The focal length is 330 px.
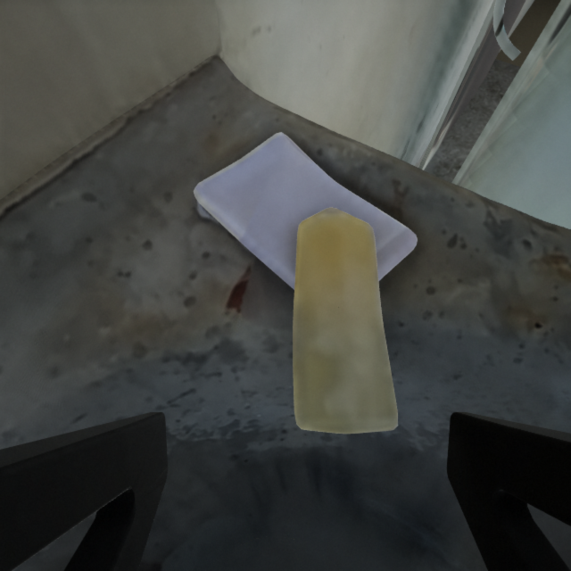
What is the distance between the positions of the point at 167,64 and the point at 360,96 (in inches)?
14.58

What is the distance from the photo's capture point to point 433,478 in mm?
233

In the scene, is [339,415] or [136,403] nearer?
[339,415]

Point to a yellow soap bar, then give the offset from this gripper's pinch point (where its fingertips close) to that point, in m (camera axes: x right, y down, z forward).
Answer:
(340, 396), offset (0.015, 0.007, 0.050)

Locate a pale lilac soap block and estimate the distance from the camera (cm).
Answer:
[261, 179], 17.2 cm

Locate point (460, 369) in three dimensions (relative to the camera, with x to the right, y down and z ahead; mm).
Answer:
(90, 43, 171)

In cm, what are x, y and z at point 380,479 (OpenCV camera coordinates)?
(7.4, 15.1, 25.8)

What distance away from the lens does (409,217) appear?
0.179m

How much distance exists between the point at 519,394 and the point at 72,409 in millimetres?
217

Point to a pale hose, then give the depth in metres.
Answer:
(503, 44), 0.884 metres

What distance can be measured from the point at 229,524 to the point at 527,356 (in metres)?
0.261

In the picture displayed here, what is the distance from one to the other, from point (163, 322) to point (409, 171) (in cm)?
15.4

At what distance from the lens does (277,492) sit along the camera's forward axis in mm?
283

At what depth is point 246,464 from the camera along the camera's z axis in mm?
272

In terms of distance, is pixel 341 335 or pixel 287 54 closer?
pixel 341 335

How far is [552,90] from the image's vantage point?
531 millimetres

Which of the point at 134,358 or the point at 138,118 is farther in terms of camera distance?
the point at 138,118

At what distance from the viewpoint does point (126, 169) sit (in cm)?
17.9

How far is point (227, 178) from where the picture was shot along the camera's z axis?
0.564 feet

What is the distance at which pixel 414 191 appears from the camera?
0.592 feet
